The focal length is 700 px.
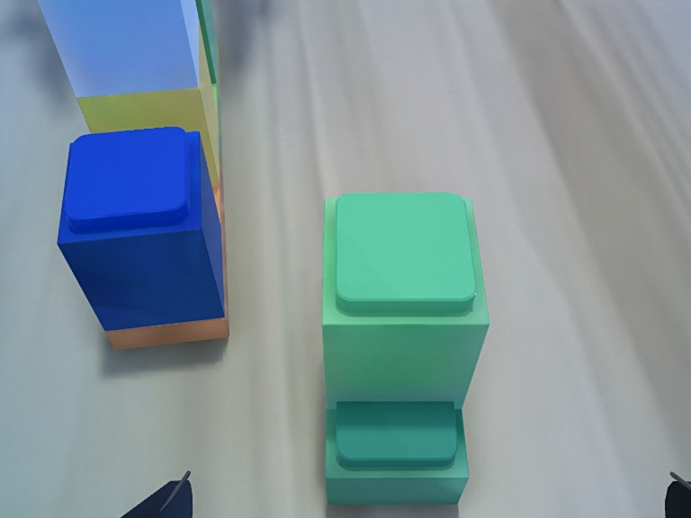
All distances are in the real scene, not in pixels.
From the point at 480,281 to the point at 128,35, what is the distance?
0.10m

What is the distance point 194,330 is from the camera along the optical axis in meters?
0.19

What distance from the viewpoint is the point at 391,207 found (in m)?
0.14

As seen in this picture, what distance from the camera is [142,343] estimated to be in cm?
19.1

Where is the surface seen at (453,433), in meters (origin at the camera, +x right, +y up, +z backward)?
(0.024, -0.038, -0.154)

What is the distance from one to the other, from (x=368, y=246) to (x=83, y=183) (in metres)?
0.07

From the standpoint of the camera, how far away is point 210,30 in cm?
23.8

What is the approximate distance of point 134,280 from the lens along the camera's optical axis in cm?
16.8

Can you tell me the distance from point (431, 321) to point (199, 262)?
2.44 inches

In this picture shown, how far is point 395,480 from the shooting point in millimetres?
154

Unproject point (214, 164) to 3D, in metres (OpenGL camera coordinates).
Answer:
(-0.039, 0.028, -0.207)

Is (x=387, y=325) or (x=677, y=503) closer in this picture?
(x=677, y=503)

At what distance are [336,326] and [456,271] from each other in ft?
0.08

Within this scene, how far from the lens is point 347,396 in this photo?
0.511 ft

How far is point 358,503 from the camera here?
0.17m

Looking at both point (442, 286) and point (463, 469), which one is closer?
point (442, 286)

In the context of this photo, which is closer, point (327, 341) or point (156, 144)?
point (327, 341)
